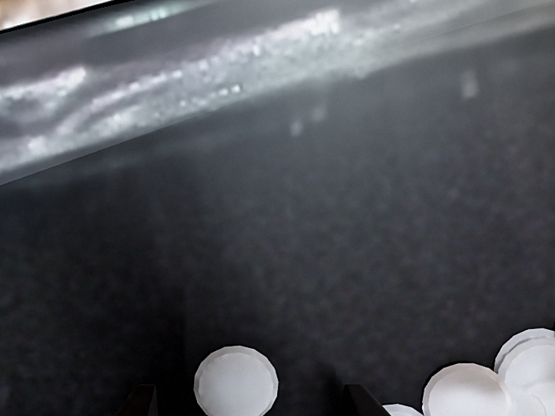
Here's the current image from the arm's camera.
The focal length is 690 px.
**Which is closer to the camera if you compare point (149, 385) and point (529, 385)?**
Point (149, 385).

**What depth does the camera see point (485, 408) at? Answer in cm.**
13 centimetres.

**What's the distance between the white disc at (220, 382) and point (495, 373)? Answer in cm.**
5 centimetres.

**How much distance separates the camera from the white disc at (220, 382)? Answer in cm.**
13 centimetres.

